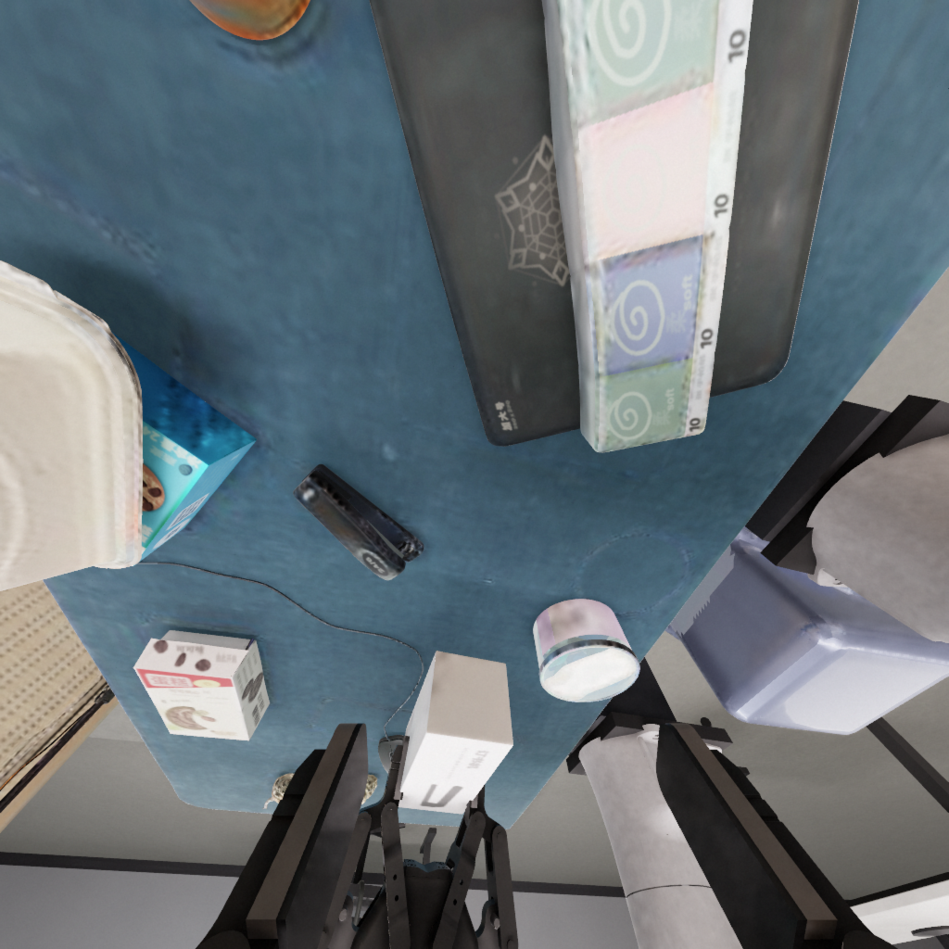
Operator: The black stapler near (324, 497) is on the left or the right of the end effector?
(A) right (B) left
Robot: B
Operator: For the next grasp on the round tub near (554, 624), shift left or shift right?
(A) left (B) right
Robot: B
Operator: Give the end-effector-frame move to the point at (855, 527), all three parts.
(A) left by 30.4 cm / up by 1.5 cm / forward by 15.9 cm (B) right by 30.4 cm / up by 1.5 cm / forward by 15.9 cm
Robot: B
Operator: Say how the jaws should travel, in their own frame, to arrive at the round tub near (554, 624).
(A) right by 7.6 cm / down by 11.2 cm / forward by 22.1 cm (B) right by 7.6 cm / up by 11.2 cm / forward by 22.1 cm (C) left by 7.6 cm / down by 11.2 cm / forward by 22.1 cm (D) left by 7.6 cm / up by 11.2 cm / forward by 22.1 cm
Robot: A
